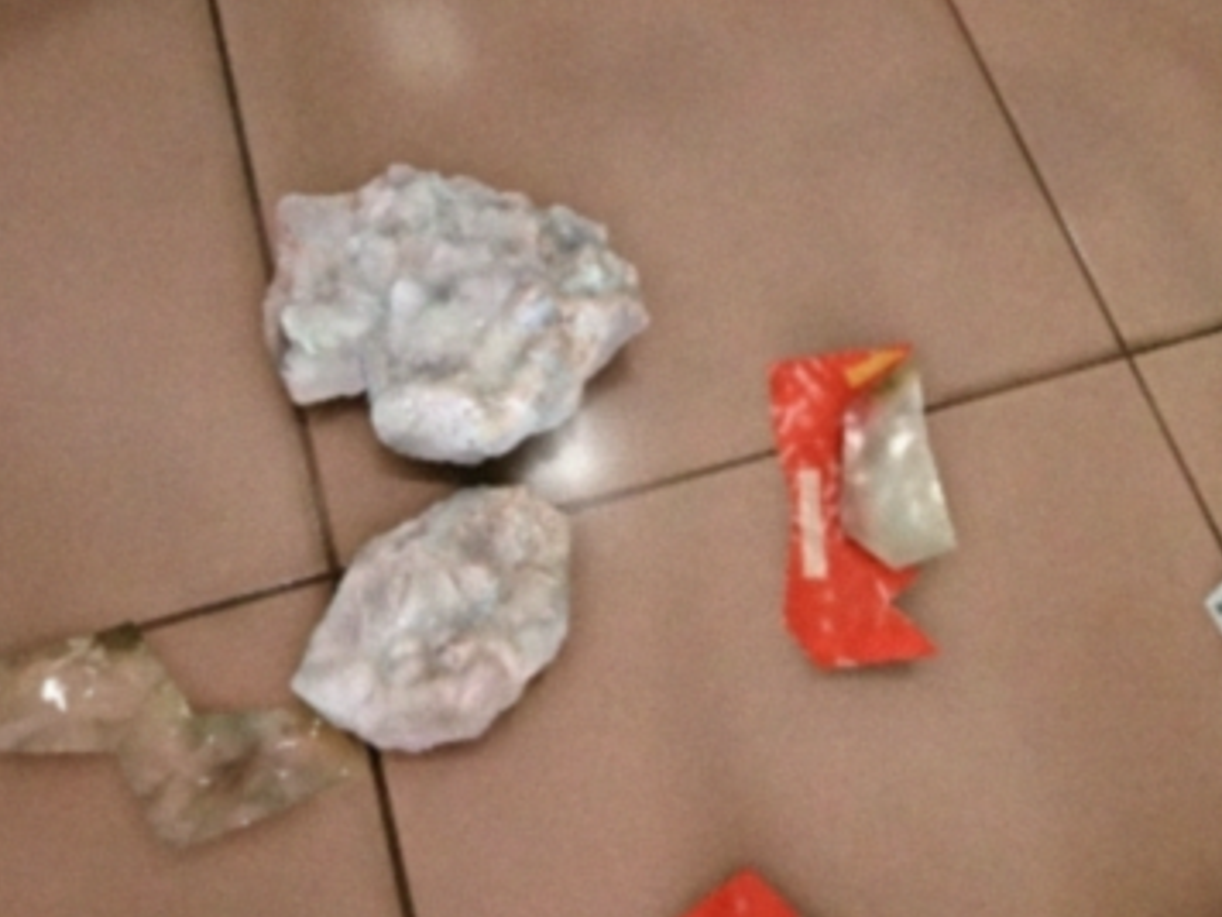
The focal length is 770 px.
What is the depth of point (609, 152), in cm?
28.4
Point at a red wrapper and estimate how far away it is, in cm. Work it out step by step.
Position in the image: (839, 568)
Edge pixels: (856, 350), (874, 662)
Size in the image = sqrt((874 - 856)**2 + (662 - 350)**2) = 313 px
Actual size ~ 10.5 cm
Depth = focal length * actual size / size in the image = 770 * 10.5 / 313 = 25.8 cm
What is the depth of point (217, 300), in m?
0.237
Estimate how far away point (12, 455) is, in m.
0.212
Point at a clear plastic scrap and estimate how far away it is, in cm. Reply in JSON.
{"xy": [152, 740], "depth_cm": 19.5}
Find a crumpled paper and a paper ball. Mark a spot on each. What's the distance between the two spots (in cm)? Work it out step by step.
Crumpled paper: at (465, 269), depth ~ 20.9 cm
Paper ball: at (410, 685), depth ~ 19.6 cm
Difference across the image ~ 10.9 cm
Depth difference = 20.9 - 19.6 = 1.3 cm
Total distance = sqrt(difference across the image**2 + depth difference**2) = sqrt(10.9**2 + 1.3**2) = 11.0 cm
